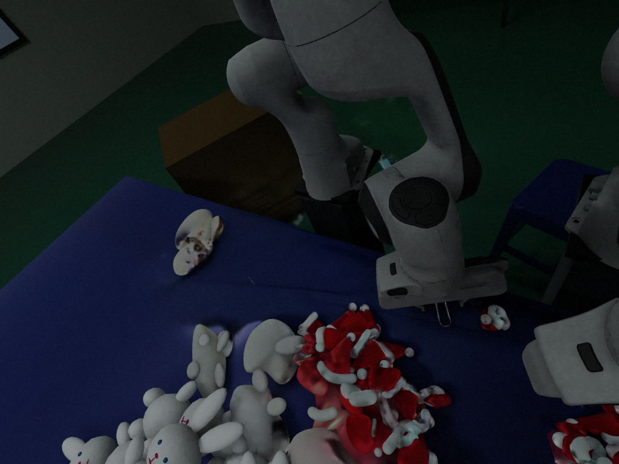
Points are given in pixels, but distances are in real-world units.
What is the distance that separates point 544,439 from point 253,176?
146.9cm

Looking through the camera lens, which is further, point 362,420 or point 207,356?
point 207,356

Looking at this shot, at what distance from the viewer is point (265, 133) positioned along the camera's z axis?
154.1 centimetres

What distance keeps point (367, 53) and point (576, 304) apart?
67.1 centimetres

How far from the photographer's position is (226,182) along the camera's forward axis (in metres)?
1.616

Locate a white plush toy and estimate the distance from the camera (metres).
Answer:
[269, 341], 0.605 metres

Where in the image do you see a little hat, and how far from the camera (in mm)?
(602,426), 416 mm

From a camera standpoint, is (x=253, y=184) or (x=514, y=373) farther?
(x=253, y=184)

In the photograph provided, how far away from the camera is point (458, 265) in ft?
1.446

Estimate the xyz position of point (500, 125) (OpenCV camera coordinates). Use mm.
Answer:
(1073, -595, 1813)

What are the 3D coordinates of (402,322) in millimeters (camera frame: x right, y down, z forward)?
(174, 168, 601)

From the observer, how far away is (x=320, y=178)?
809 millimetres

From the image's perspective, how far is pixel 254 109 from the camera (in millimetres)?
1542

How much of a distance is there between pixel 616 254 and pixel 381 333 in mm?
402

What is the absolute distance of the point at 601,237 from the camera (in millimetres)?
538

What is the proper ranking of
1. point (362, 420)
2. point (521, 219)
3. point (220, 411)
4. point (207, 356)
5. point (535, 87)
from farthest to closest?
point (535, 87), point (521, 219), point (207, 356), point (220, 411), point (362, 420)

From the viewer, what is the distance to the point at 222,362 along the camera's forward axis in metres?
0.645

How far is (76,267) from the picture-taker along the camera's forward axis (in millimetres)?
1031

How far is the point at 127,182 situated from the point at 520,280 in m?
1.591
